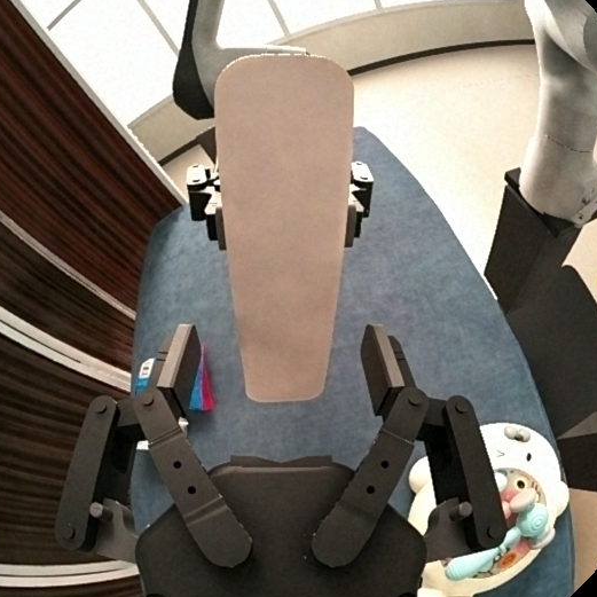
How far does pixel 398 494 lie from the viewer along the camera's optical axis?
0.298m

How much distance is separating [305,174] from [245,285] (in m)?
0.059

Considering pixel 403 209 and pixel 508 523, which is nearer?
pixel 508 523

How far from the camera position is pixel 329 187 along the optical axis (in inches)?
4.35

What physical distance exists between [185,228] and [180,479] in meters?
0.767

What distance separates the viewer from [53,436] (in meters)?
0.375

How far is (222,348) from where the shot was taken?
50.1 cm

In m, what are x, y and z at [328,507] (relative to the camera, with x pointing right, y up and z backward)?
(0.009, -0.058, -0.066)

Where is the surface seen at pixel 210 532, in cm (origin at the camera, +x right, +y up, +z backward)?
(-2.0, -5.7, -5.2)

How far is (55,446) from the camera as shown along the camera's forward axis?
1.226 ft

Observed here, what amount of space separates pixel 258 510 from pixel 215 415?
0.419 metres

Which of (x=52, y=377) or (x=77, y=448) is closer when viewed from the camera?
(x=77, y=448)

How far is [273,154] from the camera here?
10.0 centimetres

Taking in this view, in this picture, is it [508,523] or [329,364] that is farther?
[329,364]

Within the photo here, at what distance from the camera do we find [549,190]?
34.1 centimetres

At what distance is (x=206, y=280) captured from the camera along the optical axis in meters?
0.602

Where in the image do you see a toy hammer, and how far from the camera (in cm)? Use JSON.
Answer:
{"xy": [525, 503], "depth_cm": 17.6}

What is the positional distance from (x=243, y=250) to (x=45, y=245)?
1.000 m

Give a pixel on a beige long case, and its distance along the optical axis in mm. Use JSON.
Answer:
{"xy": [284, 269], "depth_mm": 133}
